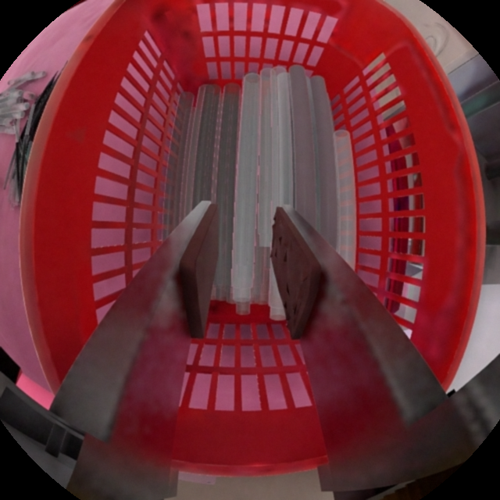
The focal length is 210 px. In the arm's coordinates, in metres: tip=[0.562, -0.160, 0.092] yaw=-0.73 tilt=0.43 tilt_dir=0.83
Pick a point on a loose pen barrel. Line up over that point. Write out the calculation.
Loose pen barrel: at (297, 85)
Spot straight below the gripper: (244, 232)
Error right in the picture ~ 0.025 m
Error up in the picture ~ 0.080 m
Picture right, in the arm's axes = (cos(yaw), sin(yaw)) = (cos(-0.73), sin(-0.73)) = (0.745, -0.667)
Picture up, in the arm's axes = (-sin(yaw), cos(yaw)) = (0.667, 0.745)
Move = error right * picture right + error up * picture up = 0.025 * (0.745, -0.667) + 0.080 * (0.667, 0.745) = (0.072, 0.043) m
Target = tip + move = (0.562, -0.160) + (0.072, 0.043) = (0.634, -0.117) m
Distance to move = sqrt(0.072**2 + 0.043**2) = 0.084 m
Already lined up (within 0.02 m)? 0.084 >= 0.02, so no
